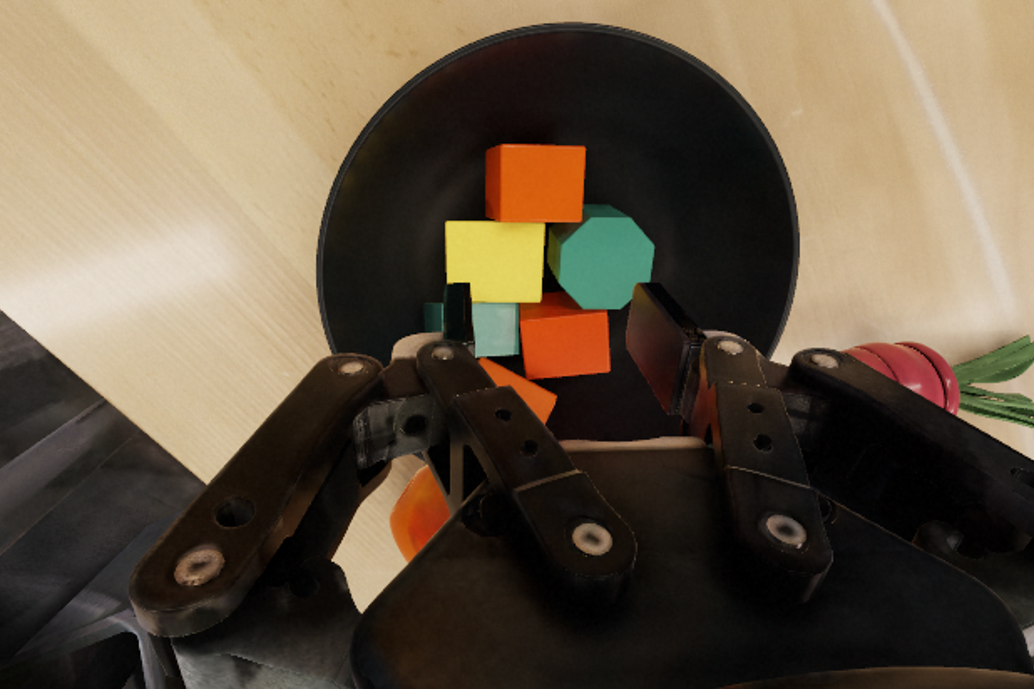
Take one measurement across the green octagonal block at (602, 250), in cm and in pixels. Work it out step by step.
Real size ~ 3.7 cm
Endpoints: (563, 287), (635, 222)
Size in the image = sqrt((635 - 563)**2 + (287 - 222)**2) = 97 px
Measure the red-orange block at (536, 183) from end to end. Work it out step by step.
Real size ~ 4.1 cm
Endpoints: (485, 183), (583, 183)
Size in the image = 583 - 485 = 98 px
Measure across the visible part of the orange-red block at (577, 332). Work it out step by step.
Real size ~ 3.6 cm
Endpoints: (522, 338), (608, 329)
Size in the image = sqrt((608 - 522)**2 + (338 - 329)**2) = 86 px
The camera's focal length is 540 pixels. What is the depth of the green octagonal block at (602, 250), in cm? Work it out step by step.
Distance = focal length * real size / size in the image = 540 * 3.7 / 97 = 20.6 cm
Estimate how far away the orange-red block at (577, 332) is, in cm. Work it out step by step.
Distance = focal length * real size / size in the image = 540 * 3.6 / 86 = 22.6 cm
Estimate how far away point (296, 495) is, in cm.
8.0
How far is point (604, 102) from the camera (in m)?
0.208
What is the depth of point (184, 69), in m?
0.217
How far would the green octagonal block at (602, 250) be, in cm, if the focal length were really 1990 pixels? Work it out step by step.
Distance = focal length * real size / size in the image = 1990 * 3.7 / 97 = 75.9 cm
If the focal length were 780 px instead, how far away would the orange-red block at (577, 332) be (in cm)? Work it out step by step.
Distance = focal length * real size / size in the image = 780 * 3.6 / 86 = 32.7 cm
